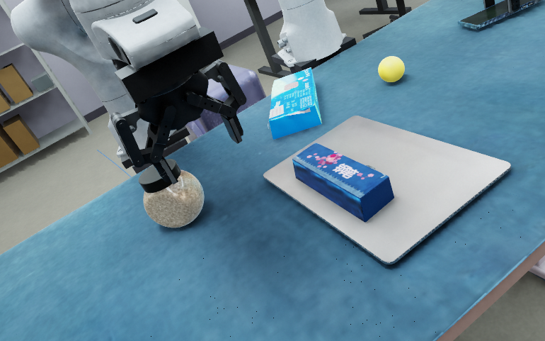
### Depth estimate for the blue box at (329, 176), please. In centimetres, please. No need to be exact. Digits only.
55

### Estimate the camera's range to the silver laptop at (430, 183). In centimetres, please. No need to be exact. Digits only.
52

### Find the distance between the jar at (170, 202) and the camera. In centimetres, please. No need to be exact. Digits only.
64

